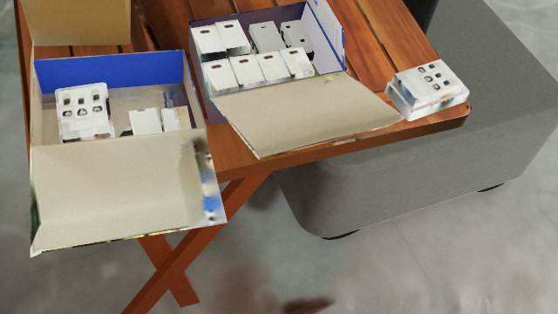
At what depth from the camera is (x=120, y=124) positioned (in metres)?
0.551

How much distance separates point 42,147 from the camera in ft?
1.574

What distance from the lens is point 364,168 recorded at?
948 mm

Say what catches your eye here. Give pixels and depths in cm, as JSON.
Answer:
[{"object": "white block", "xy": [221, 74], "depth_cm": 54.9}]

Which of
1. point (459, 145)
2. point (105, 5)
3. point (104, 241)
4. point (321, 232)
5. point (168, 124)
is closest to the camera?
point (104, 241)

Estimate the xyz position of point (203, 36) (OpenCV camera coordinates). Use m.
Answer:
(-0.072, -0.115, 0.577)

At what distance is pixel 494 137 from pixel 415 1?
27.2 centimetres

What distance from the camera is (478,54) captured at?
44.65 inches

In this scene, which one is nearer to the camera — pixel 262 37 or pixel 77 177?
pixel 77 177

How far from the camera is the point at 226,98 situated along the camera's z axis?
0.530m

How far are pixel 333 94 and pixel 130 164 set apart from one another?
0.182 metres

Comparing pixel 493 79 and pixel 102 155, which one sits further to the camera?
pixel 493 79

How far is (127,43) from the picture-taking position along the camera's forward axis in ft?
2.016

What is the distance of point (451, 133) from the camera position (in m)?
1.005

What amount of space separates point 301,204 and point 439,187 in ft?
0.847

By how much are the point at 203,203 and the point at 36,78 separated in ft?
0.700

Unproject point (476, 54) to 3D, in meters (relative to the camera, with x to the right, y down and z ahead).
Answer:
(0.370, -0.192, 1.134)

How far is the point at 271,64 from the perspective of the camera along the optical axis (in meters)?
0.562
